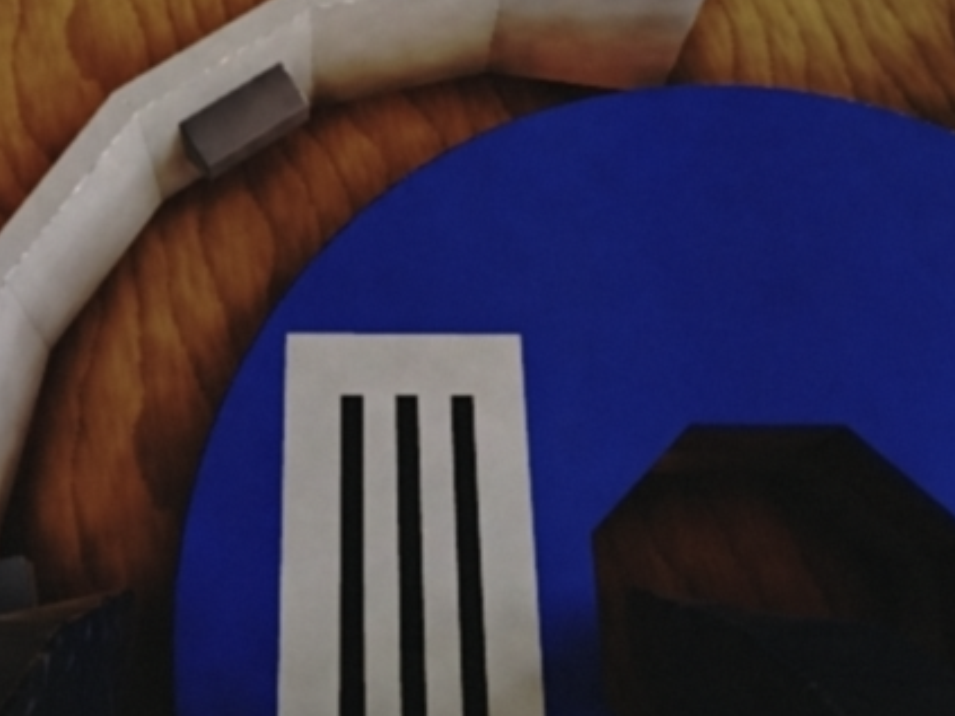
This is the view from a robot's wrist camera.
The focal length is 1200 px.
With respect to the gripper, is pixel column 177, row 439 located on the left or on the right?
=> left
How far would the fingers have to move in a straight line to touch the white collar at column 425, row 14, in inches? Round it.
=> 3
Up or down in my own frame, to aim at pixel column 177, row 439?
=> up
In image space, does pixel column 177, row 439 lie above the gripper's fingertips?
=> yes
